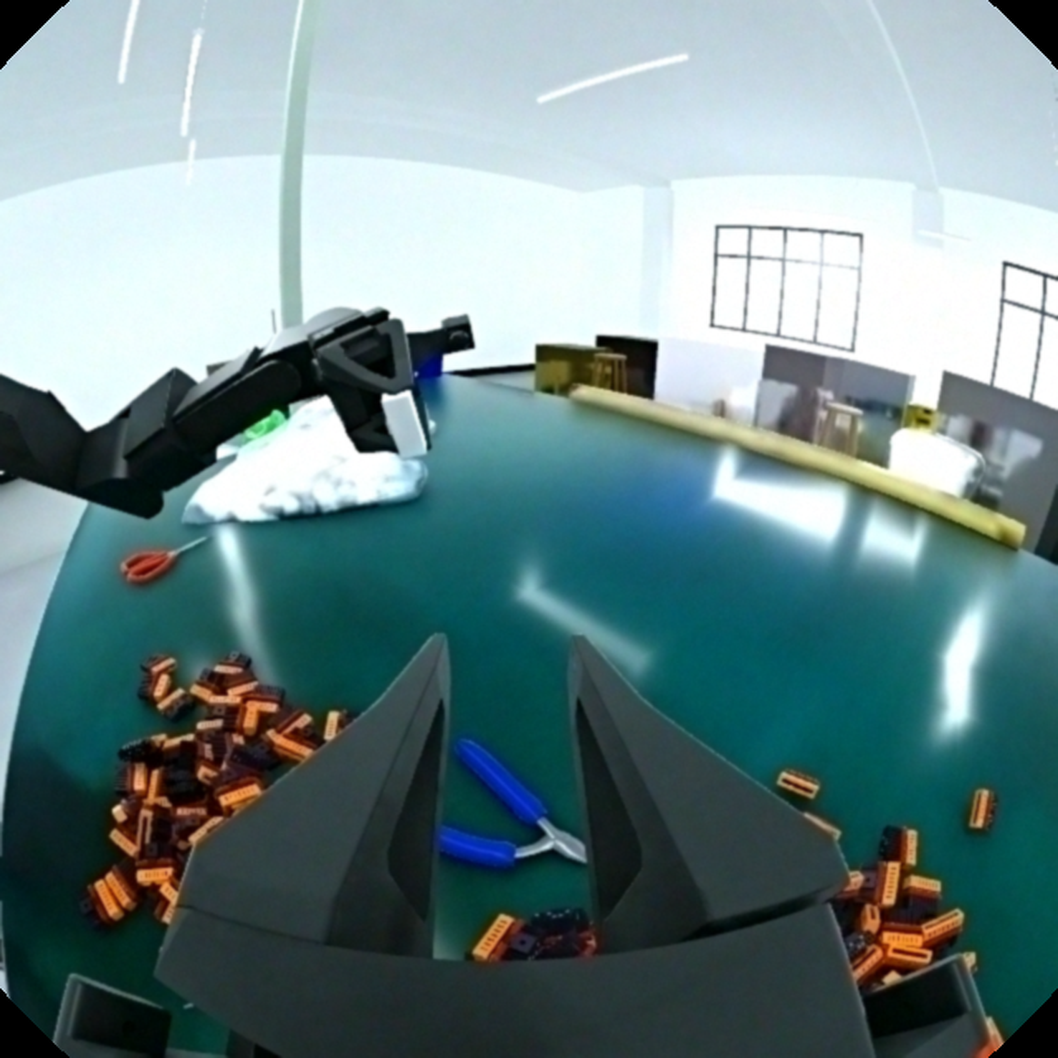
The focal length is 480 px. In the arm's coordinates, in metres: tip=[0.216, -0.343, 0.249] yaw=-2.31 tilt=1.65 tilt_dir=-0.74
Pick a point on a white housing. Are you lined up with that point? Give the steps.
White housing: at (410, 427)
Going straight down, the gripper lands at: (513, 930)
Offset right in the picture ≈ -0.062 m
Offset up in the picture ≈ 0.215 m
Picture right, in the arm's axes = (cos(yaw), sin(yaw)) = (cos(-2.31), sin(-2.31)) = (-0.674, -0.739)
Picture up, in the arm's axes = (-sin(yaw), cos(yaw)) = (0.739, -0.674)
Move = offset right · picture right + offset up · picture up = -0.062 · (-0.674, -0.739) + 0.215 · (0.739, -0.674) = (0.201, -0.099) m
New position = tip + move = (0.216, -0.343) + (0.201, -0.099) = (0.417, -0.442) m
Distance to move = √(0.201² + (-0.099)²) = 0.224 m
Lined up (within 0.02 m)? 0.224 ≥ 0.02, so no
